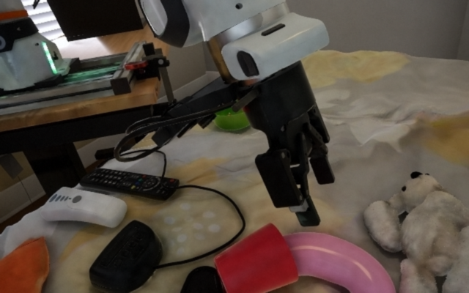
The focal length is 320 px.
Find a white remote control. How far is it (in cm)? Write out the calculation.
Pixel: (83, 203)
Endpoints: (46, 202), (126, 211)
Span in the image = sqrt((126 - 46)^2 + (211 - 202)^2) = 81 px
Physical span ≈ 13.8 cm
Depth = focal length * physical span / span in the image = 320 * 13.8 / 81 = 54.5 cm
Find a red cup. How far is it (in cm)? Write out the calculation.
Pixel: (264, 248)
Endpoints: (219, 277), (289, 249)
Span in the image = sqrt((289 - 219)^2 + (277 - 249)^2) = 75 px
Physical span ≈ 8.5 cm
Depth = focal length * physical span / span in the image = 320 * 8.5 / 75 = 36.3 cm
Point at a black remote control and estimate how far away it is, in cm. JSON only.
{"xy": [128, 187], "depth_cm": 57.8}
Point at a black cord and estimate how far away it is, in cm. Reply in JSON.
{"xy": [165, 159], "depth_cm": 63.2}
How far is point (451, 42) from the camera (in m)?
1.751
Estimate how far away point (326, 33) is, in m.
0.253
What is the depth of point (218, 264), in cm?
37.4
